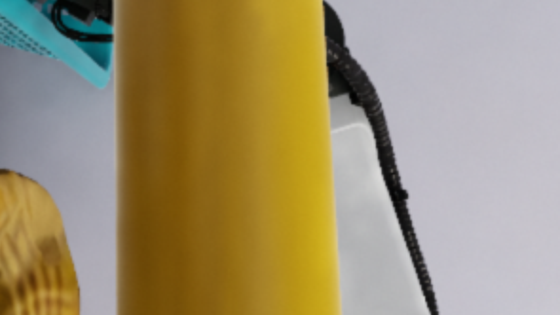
Operator: What's the distance to the spot at pixel (186, 139) from the camera position? Tell me briefly.
Robot: The scene depth at the spot at pixel (186, 139) is 8.1cm.
Operator: What's the distance to the spot at pixel (316, 164) from the camera position? Tell me briefly.
Robot: The scene depth at the spot at pixel (316, 164) is 8.5cm.
Operator: What's the distance to the spot at pixel (171, 44) from the camera position? Tell me briefly.
Robot: The scene depth at the spot at pixel (171, 44) is 8.3cm.
Operator: What's the distance to the spot at pixel (304, 112) from the camera position? Tell me briefly.
Robot: The scene depth at the spot at pixel (304, 112) is 8.5cm.
Operator: What's the distance to the spot at pixel (61, 84) from the camera position? Tell me briefly.
Robot: The scene depth at the spot at pixel (61, 84) is 71.6cm.
Operator: What's the distance to the spot at pixel (143, 84) from the camera position? Tell me briefly.
Robot: The scene depth at the spot at pixel (143, 84) is 8.4cm.
Operator: Give the depth of the spot at pixel (392, 234) relative to the camera. Use a full sentence.
Robot: Along the camera's viewing axis, the spot at pixel (392, 234) is 41.6cm out.
